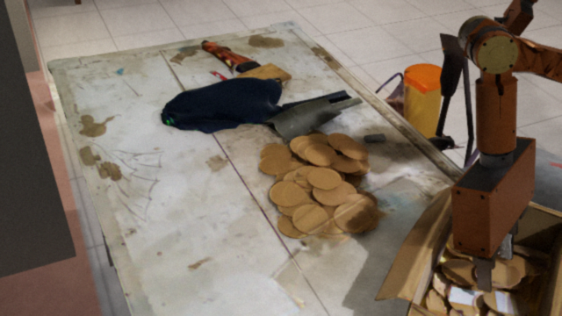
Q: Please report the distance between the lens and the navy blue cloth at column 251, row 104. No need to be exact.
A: 106 cm
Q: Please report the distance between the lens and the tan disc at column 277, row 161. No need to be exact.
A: 96 cm
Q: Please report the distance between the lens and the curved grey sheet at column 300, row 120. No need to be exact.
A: 104 cm
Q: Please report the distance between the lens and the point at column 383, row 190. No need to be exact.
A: 92 cm
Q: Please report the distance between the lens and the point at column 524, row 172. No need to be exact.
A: 68 cm
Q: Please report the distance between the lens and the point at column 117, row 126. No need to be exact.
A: 103 cm
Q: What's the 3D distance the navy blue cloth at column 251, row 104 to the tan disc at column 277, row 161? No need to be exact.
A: 16 cm
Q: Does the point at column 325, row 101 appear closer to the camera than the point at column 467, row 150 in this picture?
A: yes
